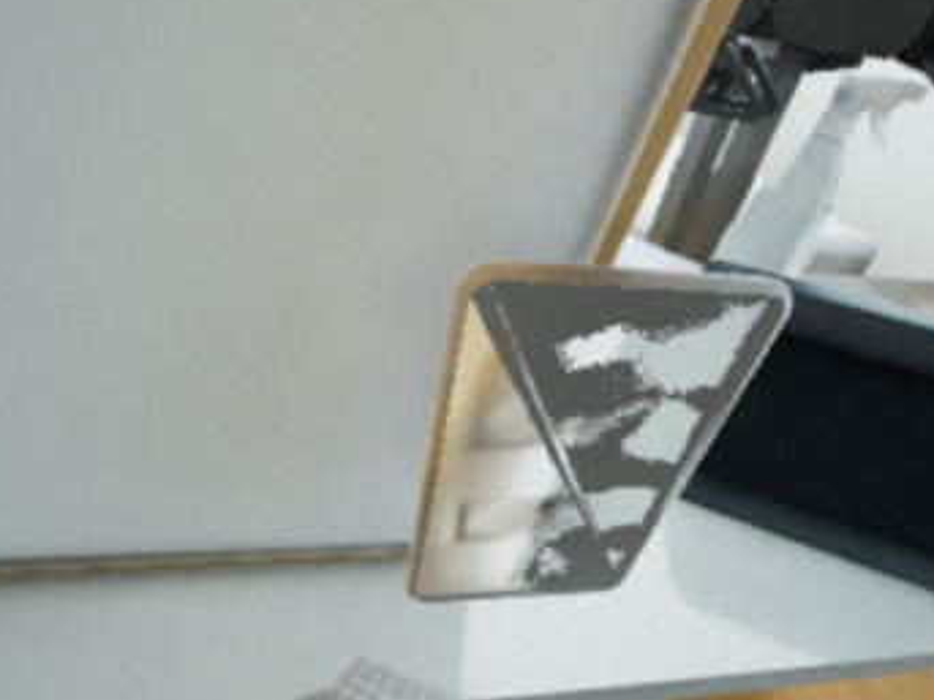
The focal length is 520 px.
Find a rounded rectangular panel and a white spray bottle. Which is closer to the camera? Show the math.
Rounded rectangular panel: pixel (570, 437), depth ≈ 15.4 cm
White spray bottle: pixel (766, 230), depth ≈ 57.5 cm
Compare the depths: 15.4 < 57.5
Answer: rounded rectangular panel
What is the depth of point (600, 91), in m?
0.124
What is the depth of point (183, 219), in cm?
13.7
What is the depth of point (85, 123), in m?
0.117
